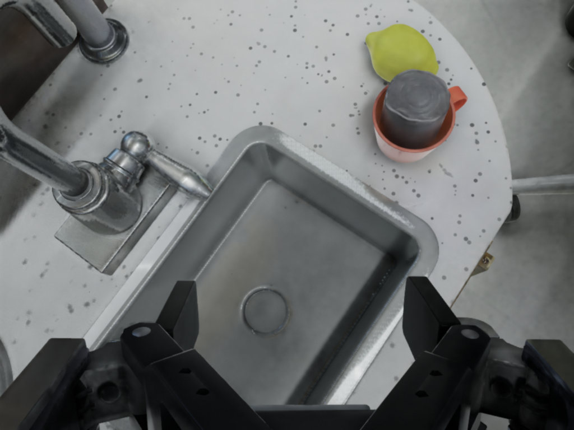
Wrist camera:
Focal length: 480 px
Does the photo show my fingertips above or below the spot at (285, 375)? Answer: above
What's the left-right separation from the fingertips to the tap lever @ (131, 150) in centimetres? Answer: 11.6 cm to the left
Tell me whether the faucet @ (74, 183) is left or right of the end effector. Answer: left
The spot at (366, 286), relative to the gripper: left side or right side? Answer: right
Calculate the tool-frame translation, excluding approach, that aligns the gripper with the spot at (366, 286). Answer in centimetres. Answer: 6.5 cm to the right, 10.0 cm down
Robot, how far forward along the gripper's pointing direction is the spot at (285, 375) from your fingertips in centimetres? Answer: about 18.4 cm
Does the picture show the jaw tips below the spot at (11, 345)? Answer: no
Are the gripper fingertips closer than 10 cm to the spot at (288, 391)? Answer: no
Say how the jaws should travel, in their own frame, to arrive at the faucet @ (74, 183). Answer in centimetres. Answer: 13.7 cm to the left, 1.6 cm up, 12.1 cm forward
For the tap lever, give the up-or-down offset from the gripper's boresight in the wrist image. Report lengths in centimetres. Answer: 2.9 cm up
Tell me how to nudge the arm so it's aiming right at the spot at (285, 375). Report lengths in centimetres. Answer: 0.6 cm to the left, 16.7 cm down
